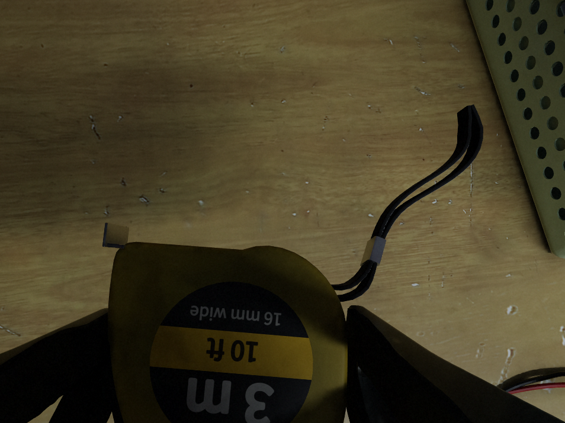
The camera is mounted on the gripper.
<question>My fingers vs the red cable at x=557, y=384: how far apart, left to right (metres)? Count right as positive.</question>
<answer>0.202</answer>
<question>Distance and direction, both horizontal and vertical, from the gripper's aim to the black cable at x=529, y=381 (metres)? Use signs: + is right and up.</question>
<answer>0.187, -0.125</answer>
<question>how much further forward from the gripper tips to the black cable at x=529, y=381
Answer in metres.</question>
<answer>0.100</answer>
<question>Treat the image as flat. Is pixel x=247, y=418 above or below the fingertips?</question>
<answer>below</answer>
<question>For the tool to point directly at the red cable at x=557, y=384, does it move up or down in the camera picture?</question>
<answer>down</answer>
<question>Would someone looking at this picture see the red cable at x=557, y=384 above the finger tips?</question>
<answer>no</answer>
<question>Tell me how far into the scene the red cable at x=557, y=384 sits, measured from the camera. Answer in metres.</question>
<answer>0.236</answer>
